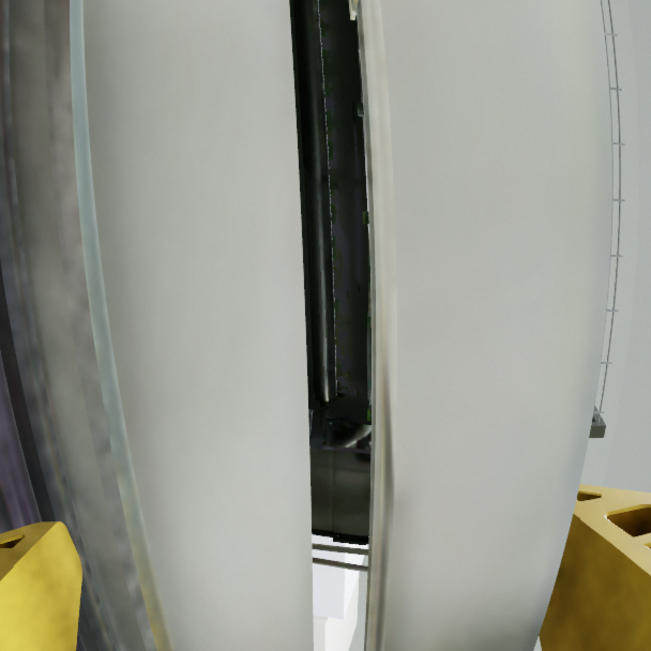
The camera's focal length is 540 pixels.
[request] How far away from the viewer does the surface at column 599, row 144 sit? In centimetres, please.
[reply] 3.9
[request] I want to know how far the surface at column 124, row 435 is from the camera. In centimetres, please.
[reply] 4.3
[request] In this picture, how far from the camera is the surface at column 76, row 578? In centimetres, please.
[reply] 8.8
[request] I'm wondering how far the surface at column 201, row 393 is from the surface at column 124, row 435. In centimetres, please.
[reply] 0.8
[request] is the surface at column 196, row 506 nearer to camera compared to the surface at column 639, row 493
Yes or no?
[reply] Yes
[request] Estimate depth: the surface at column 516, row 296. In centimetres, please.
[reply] 4.2
